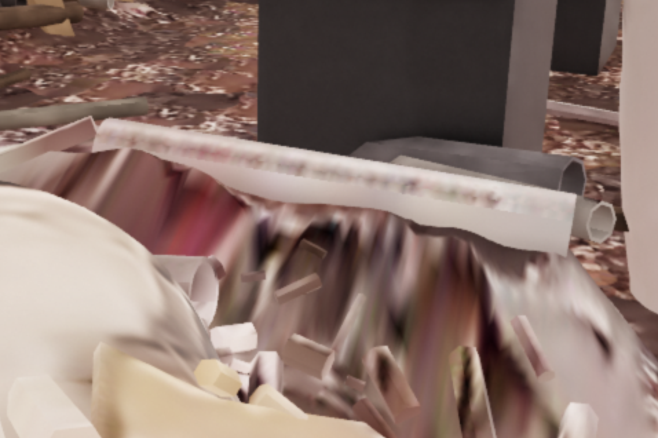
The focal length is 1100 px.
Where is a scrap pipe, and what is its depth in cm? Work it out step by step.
Location: (500, 204)
Edge pixels: (93, 141), (572, 225)
Span in the image = √((572 - 93)² + (225 - 141)²) = 486 px
Actual span ≈ 19.5 cm
Depth = focal length × actual span / span in the image = 1100 × 19.5 / 486 = 44.1 cm
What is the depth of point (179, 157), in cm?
44.2
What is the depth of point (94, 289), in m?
0.255
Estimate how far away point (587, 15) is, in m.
0.956
